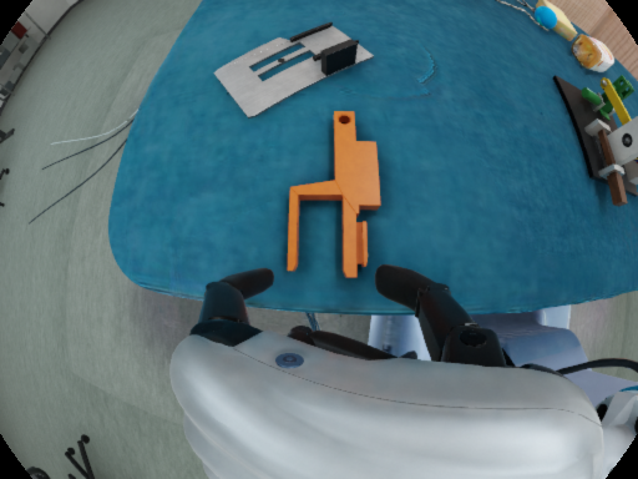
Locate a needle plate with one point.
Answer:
(332,50)

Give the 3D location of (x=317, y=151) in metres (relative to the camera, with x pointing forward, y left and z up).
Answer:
(0.191, 0.001, 0.068)

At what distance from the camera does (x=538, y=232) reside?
0.176 metres

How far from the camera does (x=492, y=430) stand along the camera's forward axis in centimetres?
2.4

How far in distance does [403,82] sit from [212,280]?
238mm

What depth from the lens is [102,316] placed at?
2.814 ft

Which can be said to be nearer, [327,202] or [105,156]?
[327,202]

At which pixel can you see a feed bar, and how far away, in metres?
[363, 160], 0.175 metres

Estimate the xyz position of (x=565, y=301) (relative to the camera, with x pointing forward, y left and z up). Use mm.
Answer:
(164, -241, -60)

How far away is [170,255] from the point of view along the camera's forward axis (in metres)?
0.181

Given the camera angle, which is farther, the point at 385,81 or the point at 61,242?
the point at 61,242

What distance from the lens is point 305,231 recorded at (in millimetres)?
181

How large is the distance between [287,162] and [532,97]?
1.001 ft

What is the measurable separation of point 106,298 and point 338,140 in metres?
1.251

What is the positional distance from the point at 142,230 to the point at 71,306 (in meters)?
1.375

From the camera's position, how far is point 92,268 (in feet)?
2.935

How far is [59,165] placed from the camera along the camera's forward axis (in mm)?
1013

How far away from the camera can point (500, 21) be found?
22.9 centimetres
